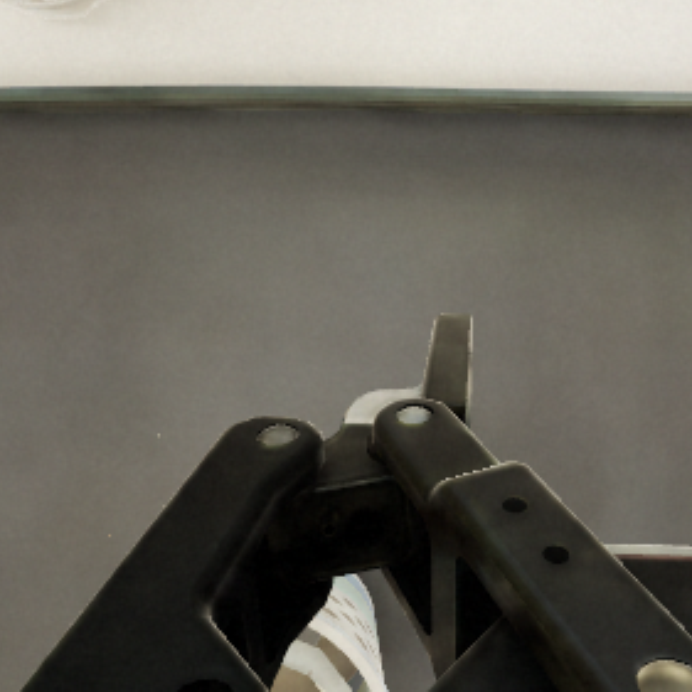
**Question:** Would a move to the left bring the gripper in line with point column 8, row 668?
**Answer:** yes

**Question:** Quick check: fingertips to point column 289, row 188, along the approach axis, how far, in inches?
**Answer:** 6.7 in

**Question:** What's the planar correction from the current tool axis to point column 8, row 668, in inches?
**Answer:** 8.5 in to the left; 7.5 in down

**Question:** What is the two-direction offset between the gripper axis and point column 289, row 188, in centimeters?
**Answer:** 10.7 cm to the left; 1.3 cm down

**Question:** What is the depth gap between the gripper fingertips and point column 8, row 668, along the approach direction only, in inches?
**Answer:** 3.7 in

